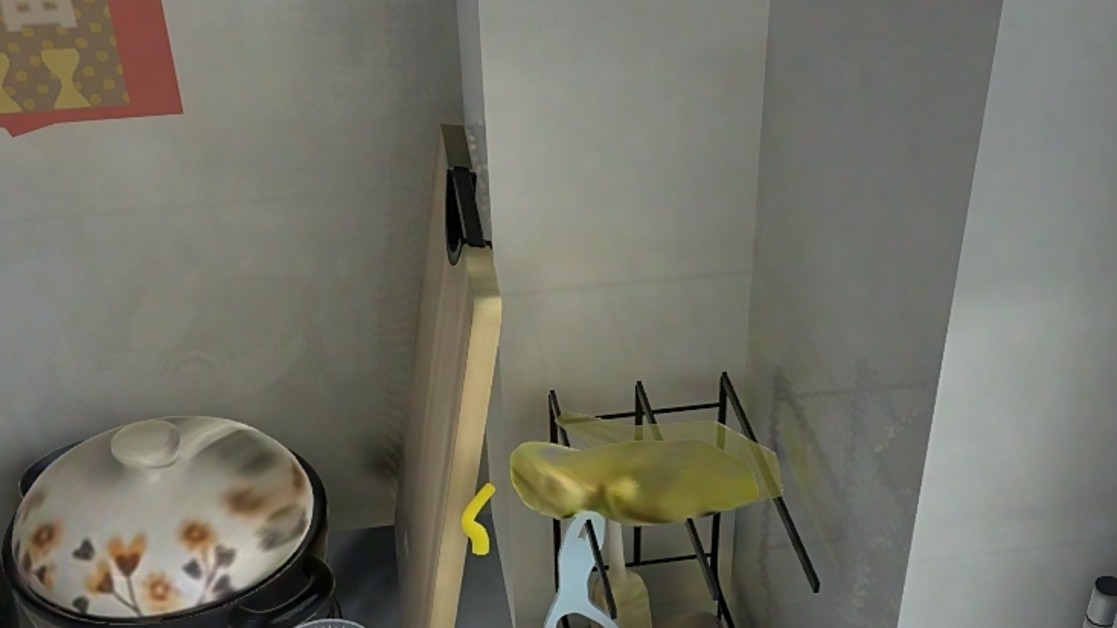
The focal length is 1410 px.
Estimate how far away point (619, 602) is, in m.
1.025
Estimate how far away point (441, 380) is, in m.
0.975
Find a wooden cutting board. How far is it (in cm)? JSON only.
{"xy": [435, 586], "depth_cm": 96.4}
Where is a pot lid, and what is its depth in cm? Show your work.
Pixel: (212, 477)
Opposite edges: (12, 554), (309, 480)
Apparent size = √((309 − 12)² + (554 − 480)²) = 306 px
Real size ≈ 21.8 cm
Depth = focal length × real size / apparent size = 1410 × 21.8 / 306 = 100.5 cm
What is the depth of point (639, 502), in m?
0.867
